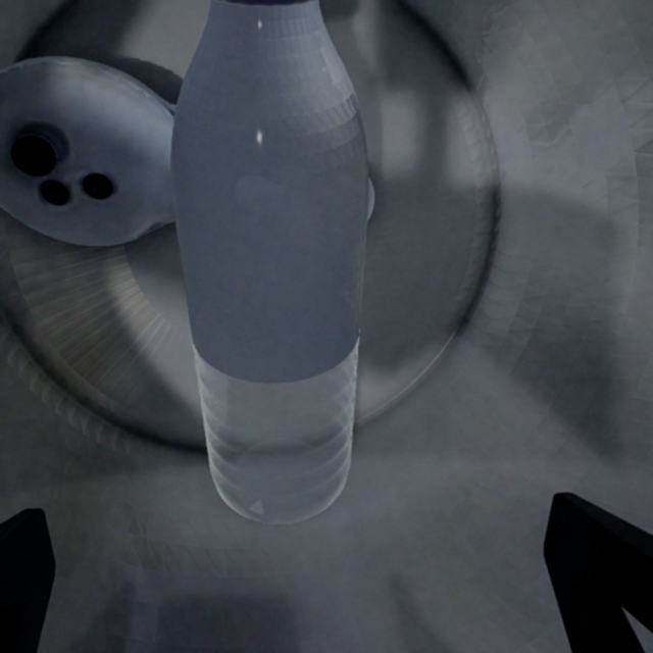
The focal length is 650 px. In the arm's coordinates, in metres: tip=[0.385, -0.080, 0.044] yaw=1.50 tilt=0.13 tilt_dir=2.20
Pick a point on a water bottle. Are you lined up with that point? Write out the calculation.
Water bottle: at (269, 156)
Going straight down, the gripper lands at: (265, 339)
Gap right in the picture ≈ 0.002 m
Gap up in the picture ≈ 0.056 m
Picture right, in the arm's axes = (cos(yaw), sin(yaw)) = (cos(1.50), sin(1.50)) = (0.071, 0.997)
Picture up, in the arm's axes = (-sin(yaw), cos(yaw)) = (-0.997, 0.071)
Move = gap right × picture right + gap up × picture up = 0.002 × (0.071, 0.997) + 0.056 × (-0.997, 0.071) = (-0.056, 0.006) m
Target = tip + move = (0.385, -0.080) + (-0.056, 0.006) = (0.329, -0.074) m
Distance to move = √((-0.056)² + 0.006²) = 0.056 m
Lined up (within 0.02 m)? 0.056 ≥ 0.02, so no
